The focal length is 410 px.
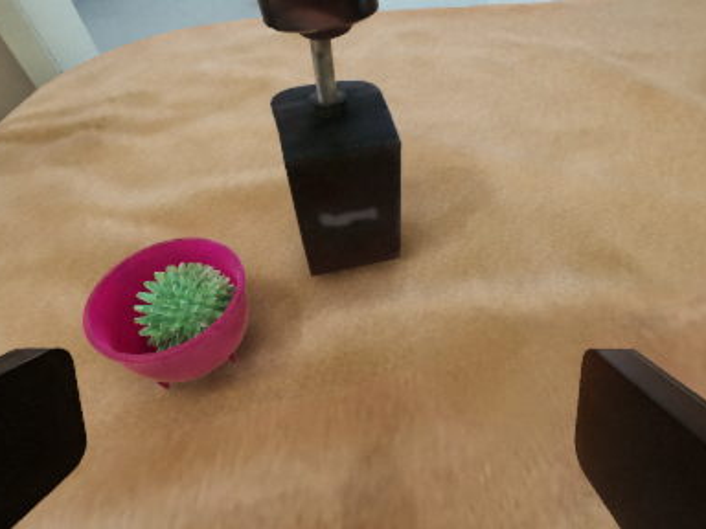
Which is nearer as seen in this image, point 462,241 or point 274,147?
point 462,241

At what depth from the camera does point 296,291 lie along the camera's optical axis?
0.205m

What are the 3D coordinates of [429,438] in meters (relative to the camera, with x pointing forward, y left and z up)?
(0.149, -0.029, -0.064)

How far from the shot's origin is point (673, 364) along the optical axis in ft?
0.510

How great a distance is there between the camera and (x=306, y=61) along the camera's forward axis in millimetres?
396

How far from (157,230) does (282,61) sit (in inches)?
9.42

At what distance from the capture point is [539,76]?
34.0 cm

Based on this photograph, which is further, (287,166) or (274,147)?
(274,147)

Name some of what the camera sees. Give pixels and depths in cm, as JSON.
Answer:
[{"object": "black clamp", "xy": [330, 184], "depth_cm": 16.6}]

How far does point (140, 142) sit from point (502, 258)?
274mm

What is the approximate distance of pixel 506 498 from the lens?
0.434 feet

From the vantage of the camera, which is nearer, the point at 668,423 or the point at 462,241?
the point at 668,423

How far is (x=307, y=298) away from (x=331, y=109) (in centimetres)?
8.8

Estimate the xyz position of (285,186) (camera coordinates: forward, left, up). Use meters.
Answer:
(0.264, 0.042, 0.050)

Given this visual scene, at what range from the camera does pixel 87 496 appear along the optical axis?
15.1 cm

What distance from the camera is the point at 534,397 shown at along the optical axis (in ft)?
0.510

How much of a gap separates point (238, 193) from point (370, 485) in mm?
190

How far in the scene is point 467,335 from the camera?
179 mm
